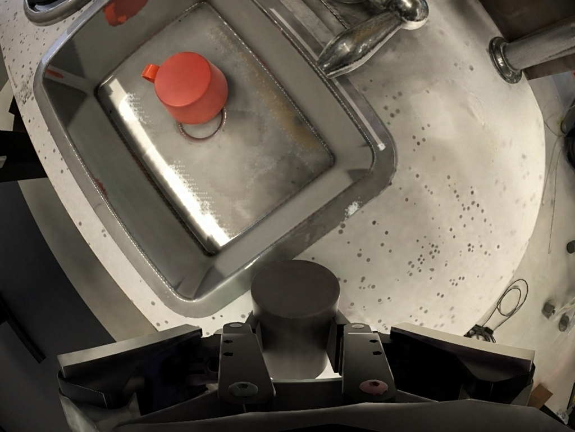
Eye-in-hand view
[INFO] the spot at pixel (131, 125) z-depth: 208 mm.
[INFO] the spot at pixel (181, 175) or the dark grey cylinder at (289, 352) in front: The dark grey cylinder at (289, 352).
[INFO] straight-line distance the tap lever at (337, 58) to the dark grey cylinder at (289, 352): 147 mm.
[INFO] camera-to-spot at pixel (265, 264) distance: 165 mm.
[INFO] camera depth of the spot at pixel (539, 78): 705 mm.
